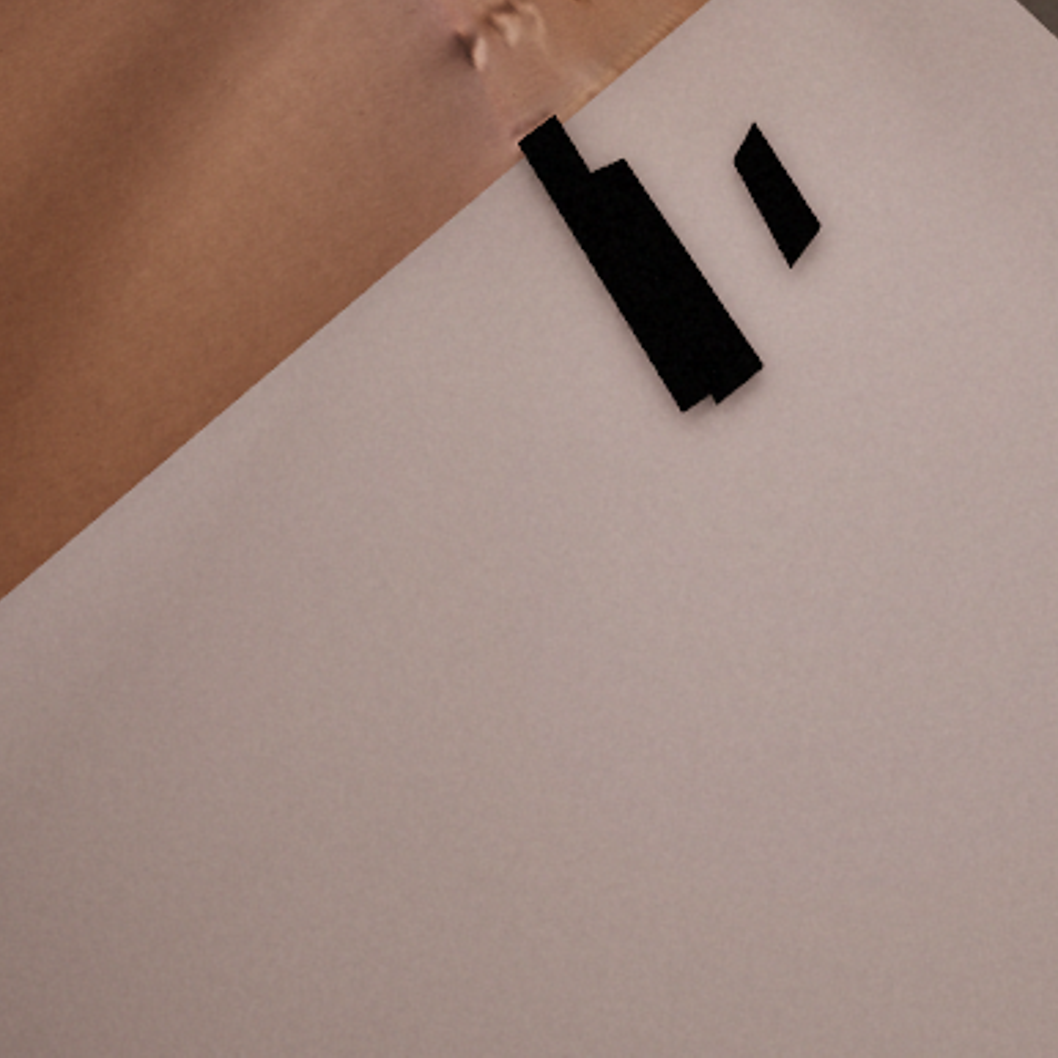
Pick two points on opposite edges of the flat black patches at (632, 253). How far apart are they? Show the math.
Actual span ≈ 19.9 cm
Opposite edges: (545, 122), (728, 396)
Span in pixels = √((728 − 545)² + (396 − 122)²) = 329 px
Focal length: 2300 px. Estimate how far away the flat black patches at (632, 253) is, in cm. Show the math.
Depth = focal length × actual span / span in pixels = 2300 × 19.9 / 329 = 139.1 cm
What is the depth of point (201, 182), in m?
1.341
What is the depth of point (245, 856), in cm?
122.9
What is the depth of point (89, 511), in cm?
127.9
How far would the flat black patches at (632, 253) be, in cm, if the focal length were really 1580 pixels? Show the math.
Depth = focal length × actual span / span in pixels = 1580 × 19.9 / 329 = 95.6 cm
